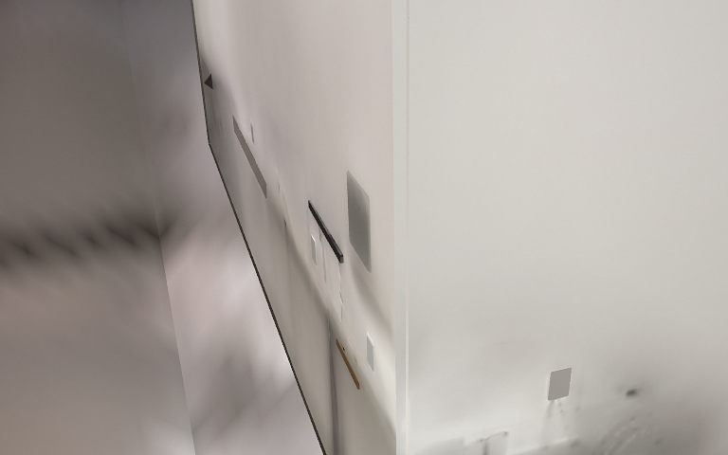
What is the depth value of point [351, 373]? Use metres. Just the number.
3.15

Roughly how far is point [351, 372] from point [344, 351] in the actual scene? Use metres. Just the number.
0.11

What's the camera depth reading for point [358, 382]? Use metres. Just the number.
3.07

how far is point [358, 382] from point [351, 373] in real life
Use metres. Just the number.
0.09

